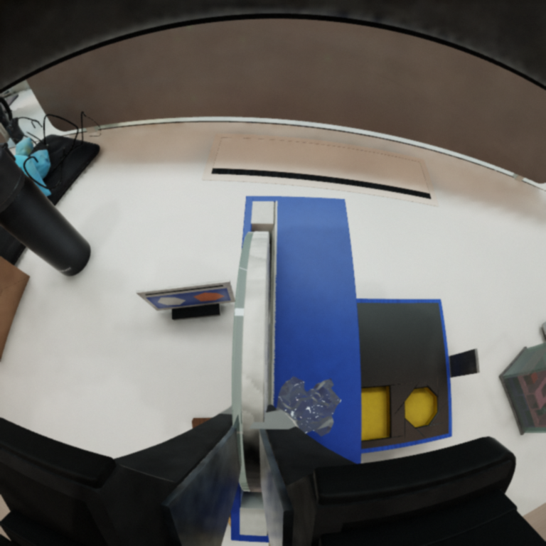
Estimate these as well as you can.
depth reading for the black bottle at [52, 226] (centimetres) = 26.7
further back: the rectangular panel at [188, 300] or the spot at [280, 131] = spot at [280, 131]
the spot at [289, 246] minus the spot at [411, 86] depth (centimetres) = -22.1
